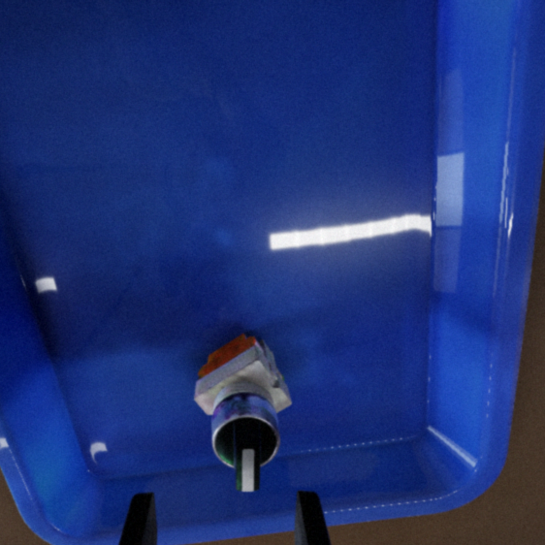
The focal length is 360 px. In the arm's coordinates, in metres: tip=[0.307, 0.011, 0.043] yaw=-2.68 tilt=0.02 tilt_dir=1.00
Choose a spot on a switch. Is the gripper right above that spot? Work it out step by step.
Switch: at (242, 409)
Spot straight below the gripper: (228, 443)
Error right in the image ≈ 0.005 m
Error up in the image ≈ 0.013 m
Image right, in the arm's axes = (cos(yaw), sin(yaw)) = (cos(-2.68), sin(-2.68)) = (-0.895, -0.445)
Image up, in the arm's axes = (-sin(yaw), cos(yaw)) = (0.445, -0.895)
Move = error right · image right + error up · image up = 0.005 · (-0.895, -0.445) + 0.013 · (0.445, -0.895) = (0.001, -0.014) m
New position = tip + move = (0.307, 0.011) + (0.001, -0.014) = (0.308, -0.003) m
Length of the move = √(0.001² + (-0.014)²) = 0.014 m
Lined up (within 0.02 m)? 0.014 < 0.02, so yes
